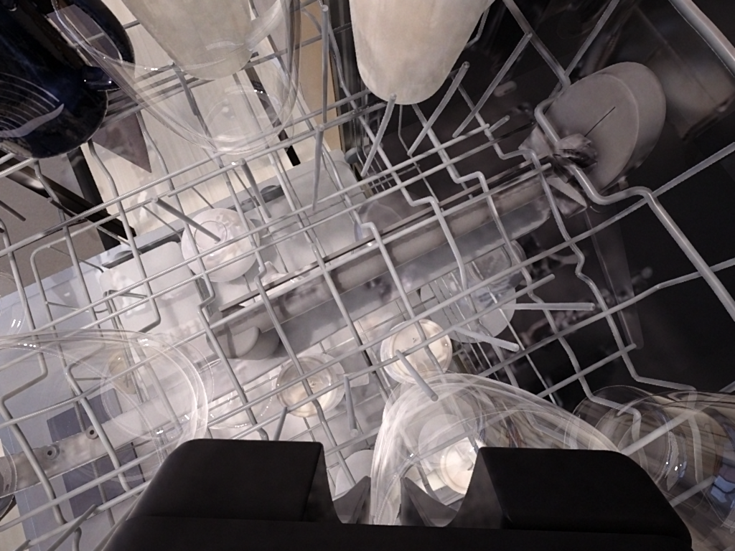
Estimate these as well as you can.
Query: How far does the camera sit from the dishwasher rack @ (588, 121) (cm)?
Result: 21.3 cm
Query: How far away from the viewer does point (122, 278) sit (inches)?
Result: 21.6 in
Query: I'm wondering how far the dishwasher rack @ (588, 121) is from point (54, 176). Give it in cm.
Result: 112.7 cm
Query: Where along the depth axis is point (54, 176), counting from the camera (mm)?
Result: 911 mm
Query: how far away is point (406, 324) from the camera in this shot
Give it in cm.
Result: 23.0 cm
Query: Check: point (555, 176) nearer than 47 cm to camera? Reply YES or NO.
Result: YES
